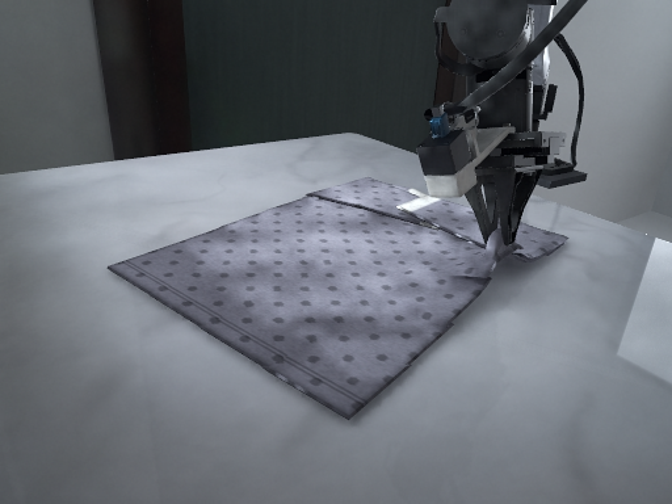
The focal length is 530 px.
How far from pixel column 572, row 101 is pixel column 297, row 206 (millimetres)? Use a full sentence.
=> Pixel column 572, row 101 lies at a distance from pixel column 297, row 206 of about 1859 mm.
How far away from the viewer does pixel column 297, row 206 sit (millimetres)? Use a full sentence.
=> The camera's distance to pixel column 297, row 206 comes out to 670 mm.
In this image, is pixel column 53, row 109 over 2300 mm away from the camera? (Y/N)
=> N
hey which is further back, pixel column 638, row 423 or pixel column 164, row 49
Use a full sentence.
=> Comparing how far pixel column 638, row 423 and pixel column 164, row 49 are from the camera, the farther is pixel column 164, row 49.
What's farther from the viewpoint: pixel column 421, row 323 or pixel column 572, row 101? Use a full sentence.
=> Of pixel column 421, row 323 and pixel column 572, row 101, the one sitting further away is pixel column 572, row 101.
